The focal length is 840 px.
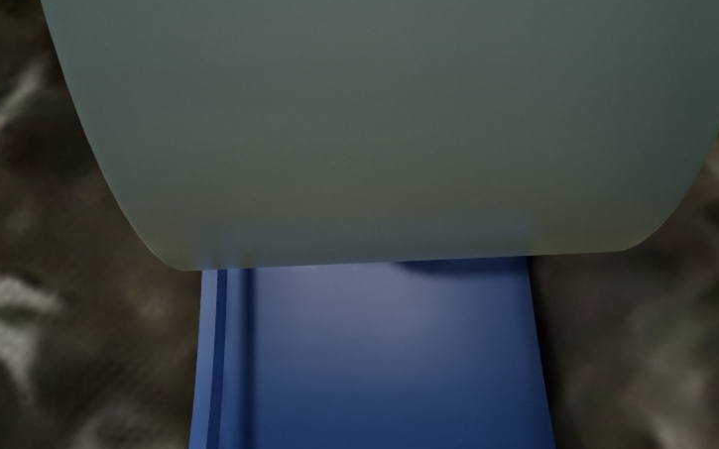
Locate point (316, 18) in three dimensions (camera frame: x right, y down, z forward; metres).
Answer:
(-0.003, -0.014, 0.055)

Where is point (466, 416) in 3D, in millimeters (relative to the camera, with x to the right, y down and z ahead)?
(16, 29, 127)

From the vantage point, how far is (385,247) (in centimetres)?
7.9

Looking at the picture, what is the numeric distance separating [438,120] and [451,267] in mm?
81

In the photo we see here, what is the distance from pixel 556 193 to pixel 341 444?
0.069 m

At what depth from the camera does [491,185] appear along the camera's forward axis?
0.068 m

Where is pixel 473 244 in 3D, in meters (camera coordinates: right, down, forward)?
(0.011, 0.002, 0.080)

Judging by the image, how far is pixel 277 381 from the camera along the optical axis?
13.2 centimetres

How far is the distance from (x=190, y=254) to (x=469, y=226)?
0.086 ft

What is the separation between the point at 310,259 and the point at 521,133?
0.028m

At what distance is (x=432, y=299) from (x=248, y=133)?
0.081 m

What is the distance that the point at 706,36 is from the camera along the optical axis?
0.186ft

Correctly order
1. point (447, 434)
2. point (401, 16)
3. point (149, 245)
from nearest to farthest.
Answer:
1. point (401, 16)
2. point (149, 245)
3. point (447, 434)

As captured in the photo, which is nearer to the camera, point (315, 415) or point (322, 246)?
point (322, 246)

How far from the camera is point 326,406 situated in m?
0.129

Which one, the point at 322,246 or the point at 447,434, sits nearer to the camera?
the point at 322,246

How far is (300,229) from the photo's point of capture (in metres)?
0.074

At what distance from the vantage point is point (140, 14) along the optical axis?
0.180 ft

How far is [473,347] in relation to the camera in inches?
5.26

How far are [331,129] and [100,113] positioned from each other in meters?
0.017

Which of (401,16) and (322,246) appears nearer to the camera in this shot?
(401,16)

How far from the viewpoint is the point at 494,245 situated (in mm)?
80

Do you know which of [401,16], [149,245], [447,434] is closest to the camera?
[401,16]
